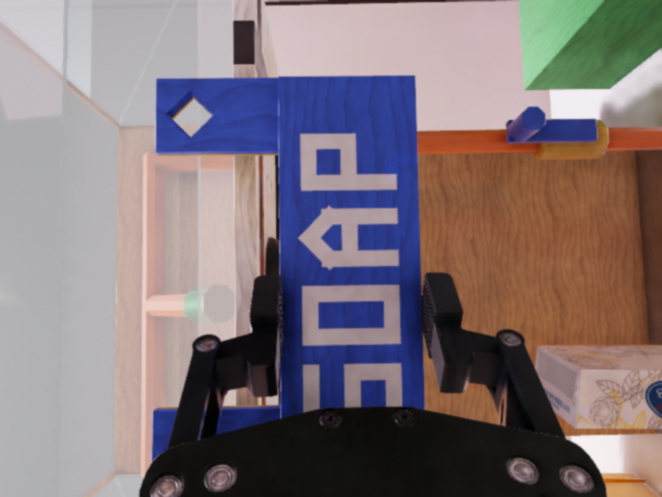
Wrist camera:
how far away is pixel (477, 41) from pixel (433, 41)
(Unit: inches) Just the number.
1.9
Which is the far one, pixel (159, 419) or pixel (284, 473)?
pixel (159, 419)
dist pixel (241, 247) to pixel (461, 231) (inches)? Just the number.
9.9
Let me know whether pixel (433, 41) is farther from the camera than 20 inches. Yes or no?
Yes.
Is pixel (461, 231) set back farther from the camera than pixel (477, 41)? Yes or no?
No.
